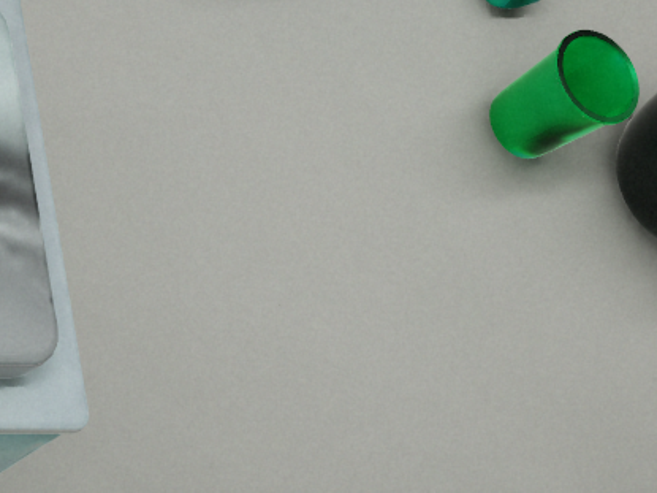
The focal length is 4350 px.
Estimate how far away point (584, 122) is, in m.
2.56
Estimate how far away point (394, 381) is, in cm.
248.9
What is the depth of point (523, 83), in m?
2.59
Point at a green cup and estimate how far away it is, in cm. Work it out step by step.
Pixel: (529, 114)
Edges: (491, 121), (631, 62)
Size in the image = √((631 − 491)² + (121 − 62)²) = 152 px
Actual size ≈ 9.2 cm
Depth = focal length × actual size ÷ size in the image = 4350 × 9.2 ÷ 152 = 263.3 cm
